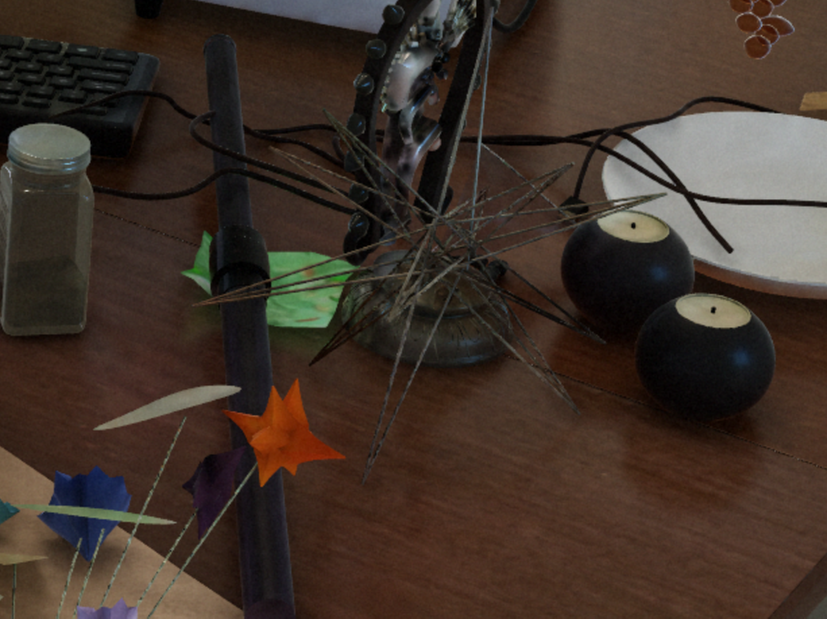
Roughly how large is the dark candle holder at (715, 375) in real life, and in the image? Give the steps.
Real span ≈ 7.0 cm
Edges: (657, 309), (753, 405)
Span in the image = sqrt((753 - 657)^2 + (405 - 309)^2) = 136 px
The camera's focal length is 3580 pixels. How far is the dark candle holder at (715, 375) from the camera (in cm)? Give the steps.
Depth = focal length * real span / span in the image = 3580 * 7.0 / 136 = 184.3 cm
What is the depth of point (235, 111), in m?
2.043
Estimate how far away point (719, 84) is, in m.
2.263
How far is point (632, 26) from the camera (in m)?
2.334
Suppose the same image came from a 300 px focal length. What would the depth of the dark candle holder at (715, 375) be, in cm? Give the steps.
Depth = focal length * real span / span in the image = 300 * 7.0 / 136 = 15.4 cm
